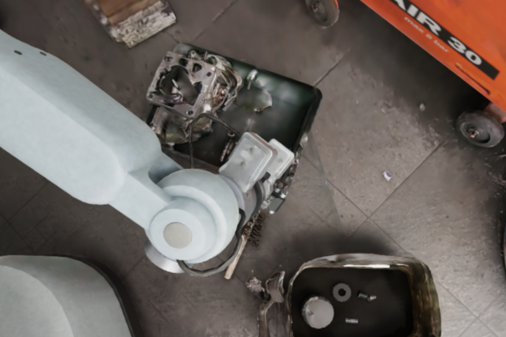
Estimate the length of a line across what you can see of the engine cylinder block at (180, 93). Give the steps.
True size ≈ 15.9 cm
Edge pixels: (155, 111), (217, 68)
Size in pixels = √((217 − 155)² + (111 − 68)²) = 75 px
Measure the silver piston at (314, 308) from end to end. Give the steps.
True size ≈ 6.7 cm
Edge pixels: (305, 299), (329, 323)
Size in pixels = √((329 − 305)² + (323 − 299)²) = 34 px
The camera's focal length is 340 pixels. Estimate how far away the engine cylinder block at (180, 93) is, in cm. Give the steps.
Depth = focal length × true size / size in pixels = 340 × 15.9 / 75 = 72.1 cm
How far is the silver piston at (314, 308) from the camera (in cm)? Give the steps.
Depth = focal length × true size / size in pixels = 340 × 6.7 / 34 = 67.0 cm
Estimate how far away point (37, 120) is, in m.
0.28
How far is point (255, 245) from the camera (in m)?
0.75
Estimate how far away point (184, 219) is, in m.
0.31
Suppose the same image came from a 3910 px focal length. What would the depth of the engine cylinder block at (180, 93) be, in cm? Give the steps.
Depth = focal length × true size / size in pixels = 3910 × 15.9 / 75 = 828.9 cm
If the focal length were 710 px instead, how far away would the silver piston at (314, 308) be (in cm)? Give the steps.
Depth = focal length × true size / size in pixels = 710 × 6.7 / 34 = 139.9 cm
